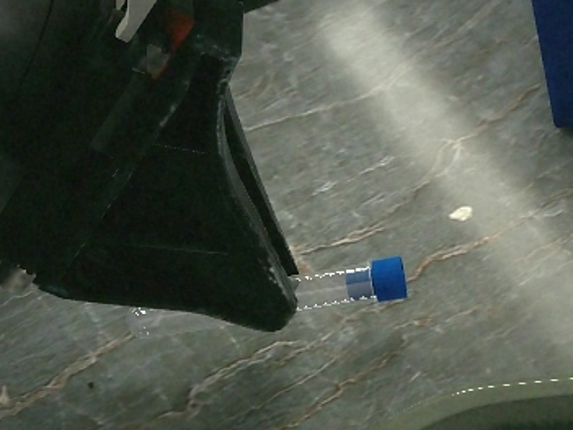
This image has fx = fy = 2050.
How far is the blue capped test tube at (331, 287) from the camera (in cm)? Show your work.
Physical size ≈ 1.2 cm
Edges: (328, 269), (335, 308)
Size in the image = √((335 - 328)² + (308 - 269)²) = 40 px
Depth = focal length · physical size / size in the image = 2050 · 1.2 / 40 = 61.5 cm
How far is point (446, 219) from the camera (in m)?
0.669
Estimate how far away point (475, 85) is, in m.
0.716
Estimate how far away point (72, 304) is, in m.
0.674
